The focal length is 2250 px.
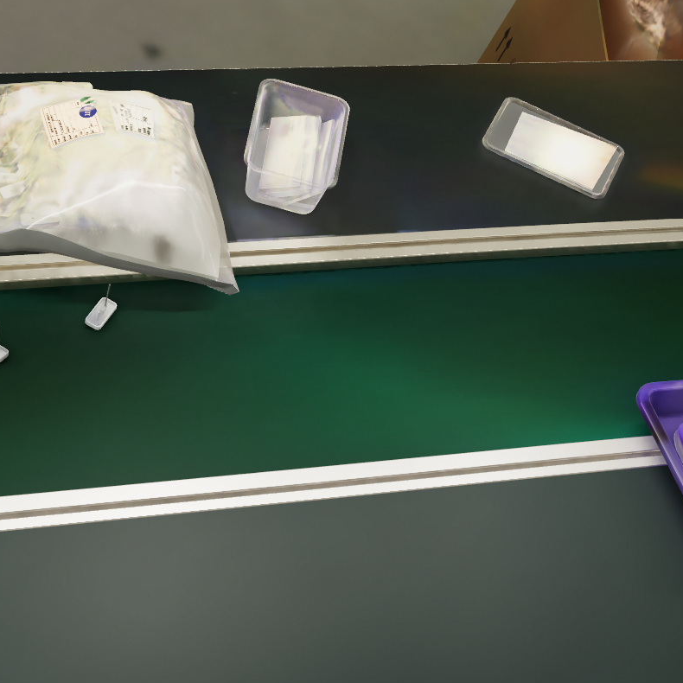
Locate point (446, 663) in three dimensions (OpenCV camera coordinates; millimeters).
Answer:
(105, 323, 2266)

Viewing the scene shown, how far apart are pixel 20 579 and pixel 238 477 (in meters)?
0.28

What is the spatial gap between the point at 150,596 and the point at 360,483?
0.976ft

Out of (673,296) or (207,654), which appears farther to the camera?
(673,296)

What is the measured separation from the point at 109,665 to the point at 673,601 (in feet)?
2.06

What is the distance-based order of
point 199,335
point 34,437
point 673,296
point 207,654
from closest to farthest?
point 207,654
point 34,437
point 199,335
point 673,296

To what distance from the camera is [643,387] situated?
8.410ft

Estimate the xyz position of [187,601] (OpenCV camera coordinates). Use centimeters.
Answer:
(-15.3, 25.8, 223.3)

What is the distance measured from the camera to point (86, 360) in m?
2.43

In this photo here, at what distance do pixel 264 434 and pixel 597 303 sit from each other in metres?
0.50

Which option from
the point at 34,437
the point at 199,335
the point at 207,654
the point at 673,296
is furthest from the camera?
the point at 673,296

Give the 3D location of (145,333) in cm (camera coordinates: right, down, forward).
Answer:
(-21.6, -0.9, 248.3)

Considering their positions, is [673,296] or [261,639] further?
[673,296]

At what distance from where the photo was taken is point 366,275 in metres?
2.64

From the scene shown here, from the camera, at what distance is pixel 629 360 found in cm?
265.9

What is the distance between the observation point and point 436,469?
8.004ft

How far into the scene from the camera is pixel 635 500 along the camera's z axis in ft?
8.16

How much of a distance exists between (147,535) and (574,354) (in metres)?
0.62

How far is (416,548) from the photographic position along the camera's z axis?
2.36 m

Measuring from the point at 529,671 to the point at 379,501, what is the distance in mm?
245

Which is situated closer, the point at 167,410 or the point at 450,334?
the point at 167,410

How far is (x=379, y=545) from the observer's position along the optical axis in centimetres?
234.8

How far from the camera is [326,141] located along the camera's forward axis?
2.69 metres
